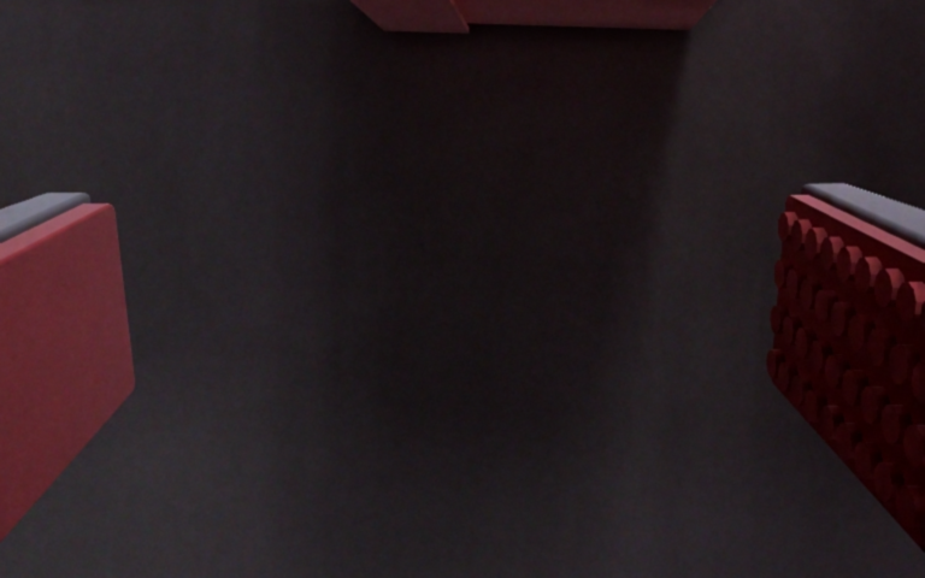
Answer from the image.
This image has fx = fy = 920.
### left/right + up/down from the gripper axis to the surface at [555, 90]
Jog 3.9 centimeters to the right and 0.5 centimeters up.

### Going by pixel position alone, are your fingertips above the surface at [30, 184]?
No.

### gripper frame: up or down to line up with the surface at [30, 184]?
To aim directly at the surface at [30, 184], the end effector must shift, in its own frame, down.

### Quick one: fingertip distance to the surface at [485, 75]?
24.9 centimeters from the fingertips.

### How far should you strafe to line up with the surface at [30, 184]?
From here, 17.1 centimeters to the left.

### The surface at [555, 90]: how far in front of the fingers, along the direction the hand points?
That'd be 24.3 centimeters.

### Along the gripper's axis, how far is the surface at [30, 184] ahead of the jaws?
Around 26.8 centimeters to go.

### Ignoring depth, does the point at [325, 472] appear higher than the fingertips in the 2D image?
No.

